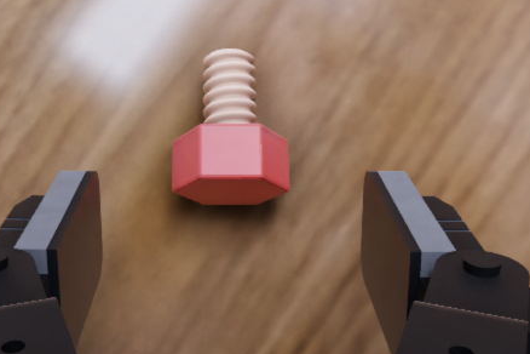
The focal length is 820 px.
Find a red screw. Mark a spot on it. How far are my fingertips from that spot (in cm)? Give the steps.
Where the fingertips would meet: at (230, 226), depth ≈ 15.4 cm
Red screw: at (220, 166), depth ≈ 17.1 cm
Ahead = object depth − fingertip depth = 17.1 − 15.4 = 1.7 cm
Right of the fingertips ≈ -0.1 cm
Down from the fingertips ≈ -1.0 cm
Straight-line distance = √(ahead² + right² + down²) = √(1.7² + (-0.1)² + (-1.0)²) = 2.0 cm
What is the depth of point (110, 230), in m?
0.195
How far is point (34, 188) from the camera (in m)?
0.198
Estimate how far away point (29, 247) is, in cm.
12.2
